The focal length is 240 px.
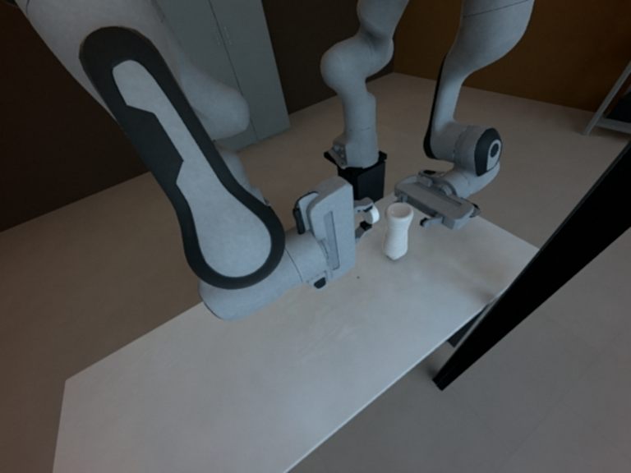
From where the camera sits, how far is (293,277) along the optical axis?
35.3 cm

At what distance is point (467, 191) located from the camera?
60.7 centimetres

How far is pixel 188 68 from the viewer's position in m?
0.482

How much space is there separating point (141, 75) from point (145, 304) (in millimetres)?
1800

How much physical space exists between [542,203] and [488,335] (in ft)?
5.186

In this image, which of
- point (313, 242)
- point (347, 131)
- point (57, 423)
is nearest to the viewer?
point (313, 242)

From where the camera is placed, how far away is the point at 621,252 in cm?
132.3

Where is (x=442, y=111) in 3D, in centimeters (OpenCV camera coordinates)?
(31.5, -31.1, 60.1)

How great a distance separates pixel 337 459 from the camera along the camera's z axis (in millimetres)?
951

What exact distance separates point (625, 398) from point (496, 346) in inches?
16.60

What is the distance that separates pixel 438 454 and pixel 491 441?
20.8cm

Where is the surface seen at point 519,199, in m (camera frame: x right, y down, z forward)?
(1.426, -0.261, 1.692)

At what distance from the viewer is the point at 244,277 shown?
0.239 meters

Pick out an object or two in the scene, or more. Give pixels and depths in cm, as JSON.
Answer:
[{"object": "white bottle", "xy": [398, 220], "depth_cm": 55.5}]

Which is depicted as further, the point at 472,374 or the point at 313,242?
the point at 472,374

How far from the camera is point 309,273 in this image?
364 millimetres

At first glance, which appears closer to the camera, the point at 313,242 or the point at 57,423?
the point at 313,242

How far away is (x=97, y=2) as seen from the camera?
0.209 metres
